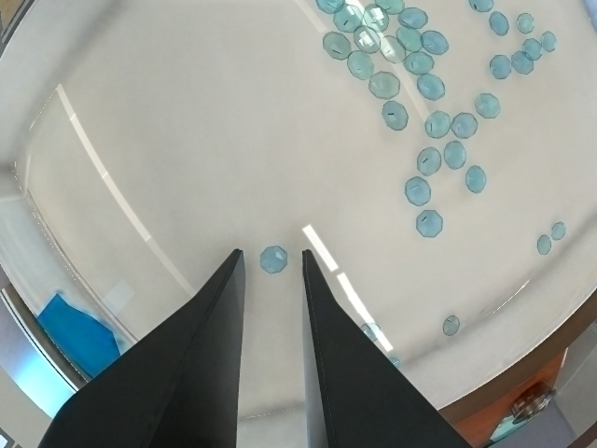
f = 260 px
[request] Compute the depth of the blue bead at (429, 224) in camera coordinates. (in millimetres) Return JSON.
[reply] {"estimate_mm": 90}
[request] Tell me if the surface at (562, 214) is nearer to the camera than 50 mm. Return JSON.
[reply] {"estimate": false}
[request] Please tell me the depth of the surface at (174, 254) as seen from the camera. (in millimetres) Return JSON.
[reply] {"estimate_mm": 105}
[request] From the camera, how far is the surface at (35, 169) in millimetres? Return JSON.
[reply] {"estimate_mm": 90}
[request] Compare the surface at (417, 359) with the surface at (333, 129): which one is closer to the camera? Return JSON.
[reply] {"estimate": "surface at (333, 129)"}
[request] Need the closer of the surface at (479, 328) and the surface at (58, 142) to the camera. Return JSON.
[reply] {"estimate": "surface at (58, 142)"}
